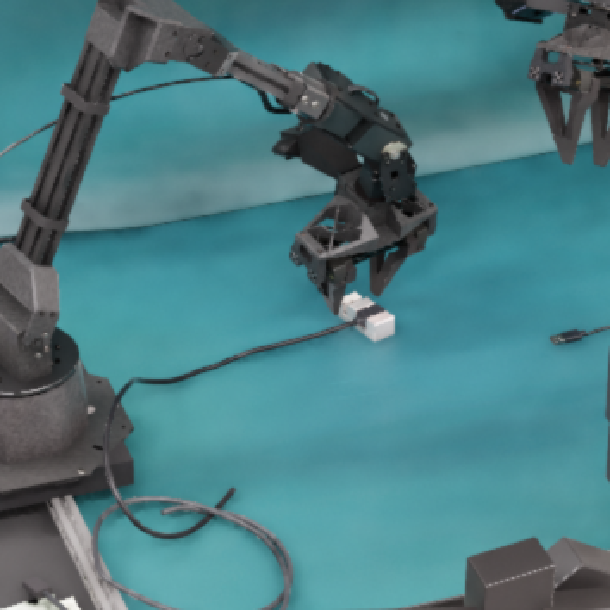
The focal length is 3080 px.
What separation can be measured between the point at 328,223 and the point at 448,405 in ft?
1.174

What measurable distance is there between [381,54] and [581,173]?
0.262m

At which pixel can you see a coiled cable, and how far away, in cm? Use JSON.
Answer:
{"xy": [242, 519], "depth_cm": 283.0}

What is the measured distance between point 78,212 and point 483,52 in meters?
0.478

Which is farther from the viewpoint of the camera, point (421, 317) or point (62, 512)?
point (421, 317)

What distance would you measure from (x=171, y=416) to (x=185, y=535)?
202mm

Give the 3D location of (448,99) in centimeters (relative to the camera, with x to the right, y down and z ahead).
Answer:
(15.7, -22.4, 336.0)

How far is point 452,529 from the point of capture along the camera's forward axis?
2828mm

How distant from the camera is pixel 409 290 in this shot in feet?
10.398

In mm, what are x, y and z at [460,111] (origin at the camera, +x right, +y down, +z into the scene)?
(170, -212, 3370)

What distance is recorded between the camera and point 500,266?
10.532ft

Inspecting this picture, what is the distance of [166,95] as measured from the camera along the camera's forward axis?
3.240 meters

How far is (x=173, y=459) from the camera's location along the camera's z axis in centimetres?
291.6

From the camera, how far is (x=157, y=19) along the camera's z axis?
2695 mm

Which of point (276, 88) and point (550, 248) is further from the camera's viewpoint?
point (550, 248)

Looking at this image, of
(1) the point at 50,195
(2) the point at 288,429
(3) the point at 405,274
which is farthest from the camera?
(3) the point at 405,274

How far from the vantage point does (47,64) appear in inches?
124.88

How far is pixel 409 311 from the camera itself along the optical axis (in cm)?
313.7
